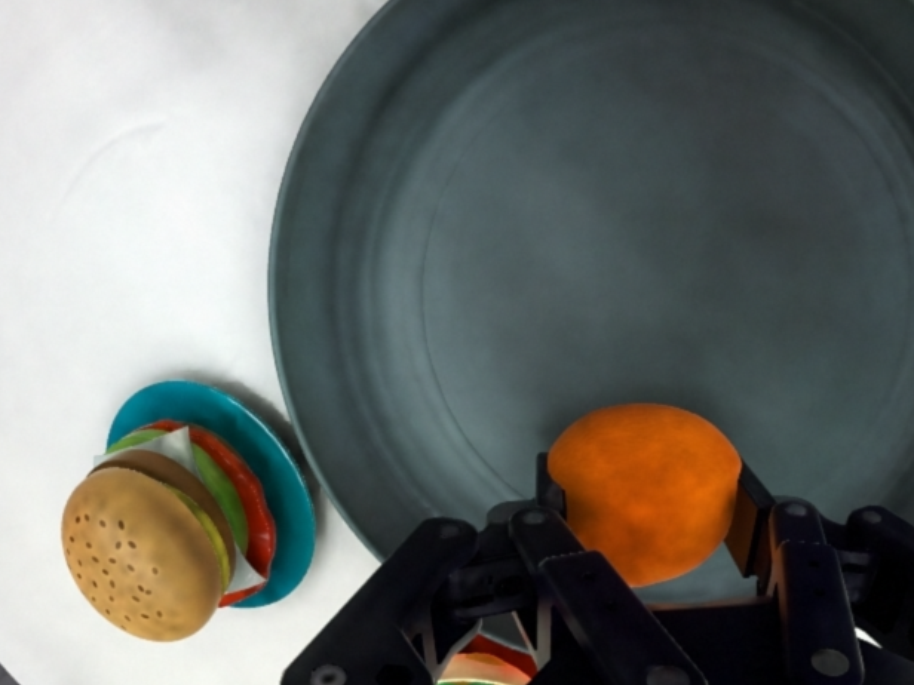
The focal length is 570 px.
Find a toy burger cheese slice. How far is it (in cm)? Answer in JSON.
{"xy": [211, 528], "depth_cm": 15.6}
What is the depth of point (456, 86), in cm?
15.4
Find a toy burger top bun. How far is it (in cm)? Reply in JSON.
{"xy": [149, 531], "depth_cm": 13.9}
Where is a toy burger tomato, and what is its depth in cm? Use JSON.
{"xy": [239, 473], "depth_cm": 18.0}
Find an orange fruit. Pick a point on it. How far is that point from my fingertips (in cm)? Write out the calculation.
Where the fingertips would meet: pixel (635, 476), depth ≈ 17.1 cm
Orange fruit: pixel (644, 473), depth ≈ 13.5 cm
Forward = object depth - fingertip depth = 13.5 - 17.1 = -3.6 cm
Right of the fingertips ≈ -0.4 cm
Down from the fingertips ≈ -0.6 cm
Total distance = √(forward² + right² + down²) = √((-3.6)² + (-0.4)² + (-0.6)²) = 3.7 cm
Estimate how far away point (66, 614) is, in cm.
22.8
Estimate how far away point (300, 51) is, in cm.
15.6
